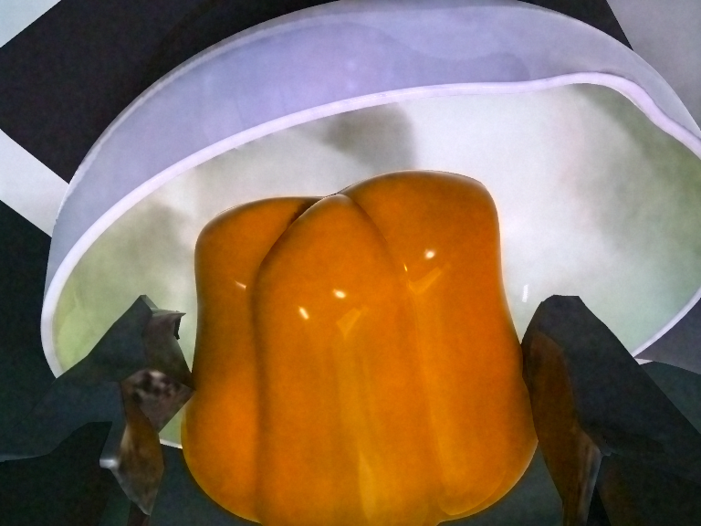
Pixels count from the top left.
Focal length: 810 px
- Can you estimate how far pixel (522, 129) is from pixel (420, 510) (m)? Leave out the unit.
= 0.071
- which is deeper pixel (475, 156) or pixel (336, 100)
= pixel (475, 156)
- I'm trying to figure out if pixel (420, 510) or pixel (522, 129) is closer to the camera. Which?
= pixel (420, 510)
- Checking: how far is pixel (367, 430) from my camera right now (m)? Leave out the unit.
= 0.100
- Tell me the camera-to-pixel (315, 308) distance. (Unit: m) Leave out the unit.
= 0.088
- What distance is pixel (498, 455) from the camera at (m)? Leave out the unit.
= 0.112
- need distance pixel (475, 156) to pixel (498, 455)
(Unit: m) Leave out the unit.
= 0.060
